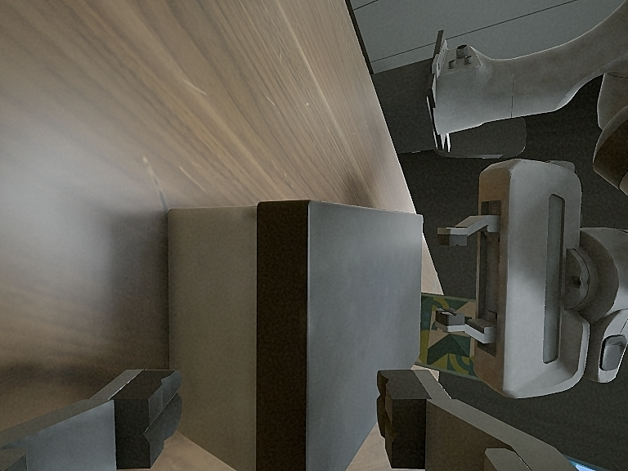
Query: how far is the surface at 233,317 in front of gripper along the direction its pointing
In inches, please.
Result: 1.1 inches
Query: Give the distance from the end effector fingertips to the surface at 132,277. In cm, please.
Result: 8.3 centimeters
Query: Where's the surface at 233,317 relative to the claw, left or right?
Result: Left
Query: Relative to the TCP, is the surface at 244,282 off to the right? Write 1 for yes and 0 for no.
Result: 0
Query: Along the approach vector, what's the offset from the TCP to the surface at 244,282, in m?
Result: 0.024 meters
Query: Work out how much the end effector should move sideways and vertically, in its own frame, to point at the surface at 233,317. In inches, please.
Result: 0.8 inches left / 0.5 inches up
